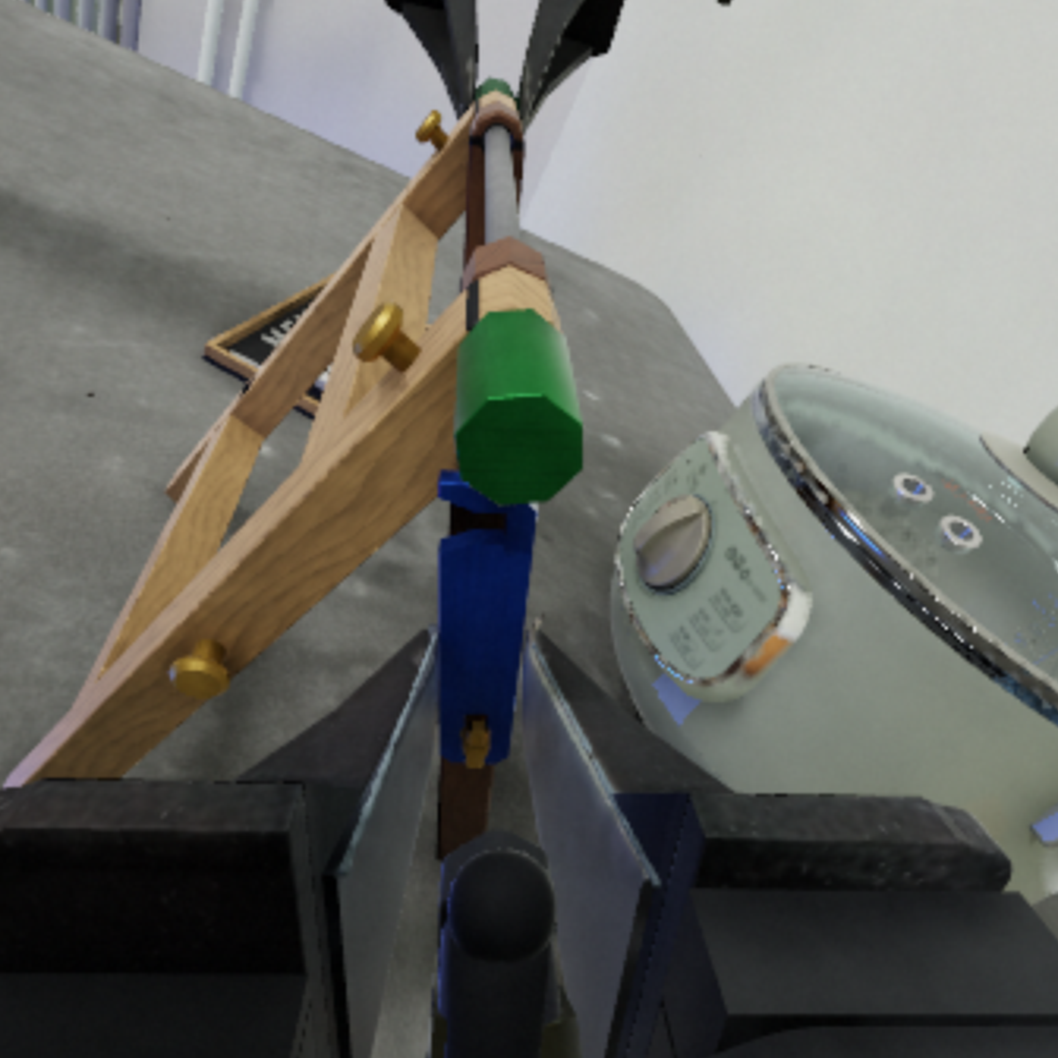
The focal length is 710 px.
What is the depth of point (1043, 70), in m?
0.495
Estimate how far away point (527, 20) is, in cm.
121.4
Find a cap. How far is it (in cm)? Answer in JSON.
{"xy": [495, 429], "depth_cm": 8.2}
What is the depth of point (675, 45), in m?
0.996
